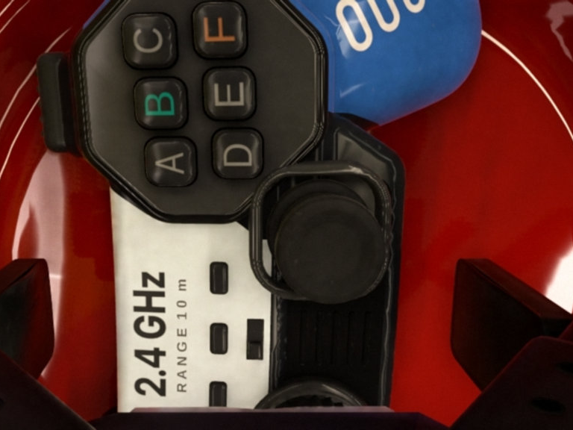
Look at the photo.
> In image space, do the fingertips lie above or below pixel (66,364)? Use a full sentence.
In the photo, the fingertips are above pixel (66,364).
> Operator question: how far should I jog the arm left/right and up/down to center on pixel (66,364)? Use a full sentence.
In its own frame, the gripper should go toward pixel (66,364) by 49 mm to the left and 27 mm down.
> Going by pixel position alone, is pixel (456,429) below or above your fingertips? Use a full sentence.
Pixel (456,429) appears below the fingertips in the camera image.
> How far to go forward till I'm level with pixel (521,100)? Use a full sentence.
Only counting the approach direction, pixel (521,100) is forward of the fingertip plane by 15 mm.
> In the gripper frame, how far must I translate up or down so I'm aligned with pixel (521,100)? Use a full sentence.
For the arm to point straight at pixel (521,100), its up/down shift in the tool frame is 42 mm up.
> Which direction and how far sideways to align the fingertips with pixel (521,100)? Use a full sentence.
Measured sideways from the fingers, the position of pixel (521,100) is 67 mm to the right.
